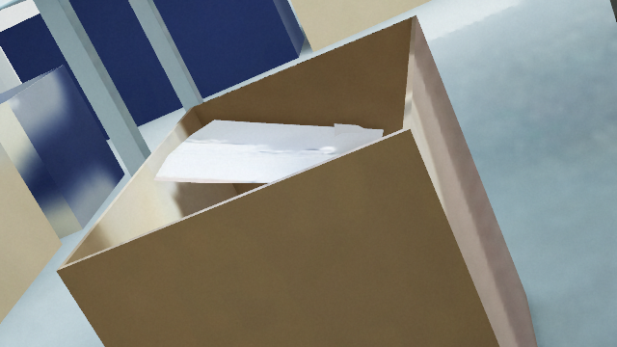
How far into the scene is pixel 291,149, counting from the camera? Seen from the camera, pixel 291,149 lies at a depth of 0.84 meters.
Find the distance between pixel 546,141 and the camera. The image puts pixel 546,141 at a depth of 1.38 meters.
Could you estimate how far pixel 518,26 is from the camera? The distance from the camera to pixel 518,26 is 2.16 meters.
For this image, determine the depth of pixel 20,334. The depth of pixel 20,334 is 1.63 meters.
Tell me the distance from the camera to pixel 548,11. The distance from the camera to pixel 548,11 is 2.17 meters.
